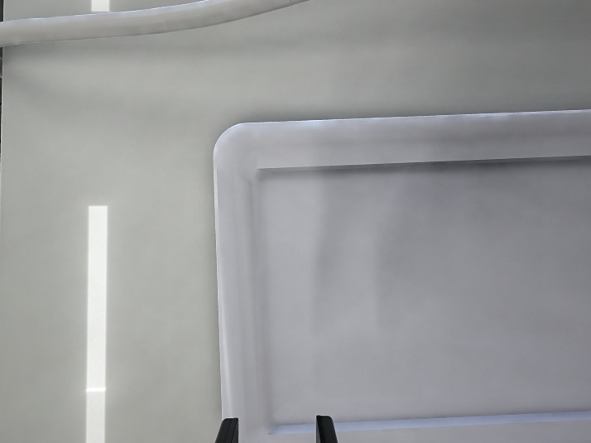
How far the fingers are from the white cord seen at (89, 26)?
About 0.210 meters

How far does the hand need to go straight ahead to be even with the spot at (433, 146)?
About 0.049 meters

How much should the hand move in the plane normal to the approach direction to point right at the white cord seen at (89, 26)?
Left 0.095 meters; up 0.186 meters

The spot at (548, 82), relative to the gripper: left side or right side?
Right

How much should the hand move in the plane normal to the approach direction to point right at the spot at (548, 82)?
Right 0.169 meters; up 0.177 meters

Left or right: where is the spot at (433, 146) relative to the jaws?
Right

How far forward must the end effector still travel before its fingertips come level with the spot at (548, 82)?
About 0.061 meters

